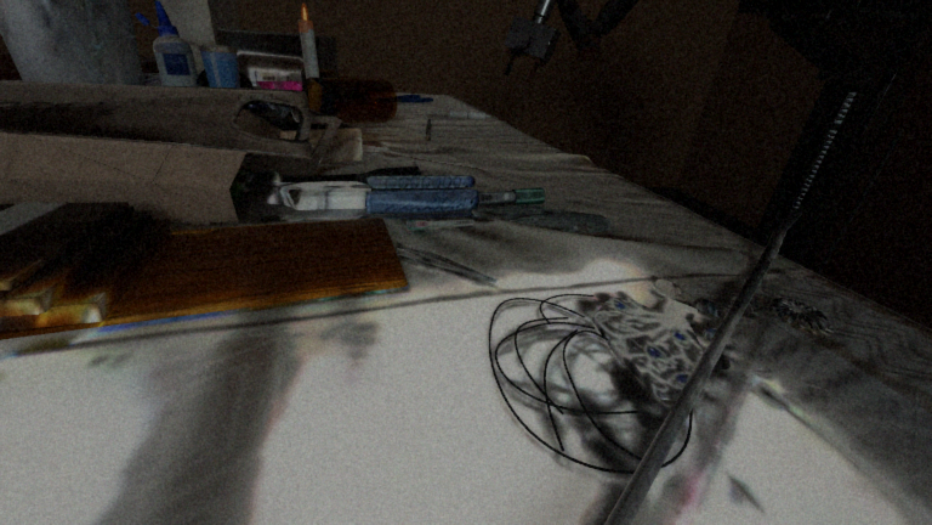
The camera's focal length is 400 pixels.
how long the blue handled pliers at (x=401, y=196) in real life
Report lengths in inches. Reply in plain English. Approximately 7.7in.
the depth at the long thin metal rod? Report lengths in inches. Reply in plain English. I'd estimate 7.3in.
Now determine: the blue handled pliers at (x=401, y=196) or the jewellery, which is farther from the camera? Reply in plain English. The blue handled pliers is further away.
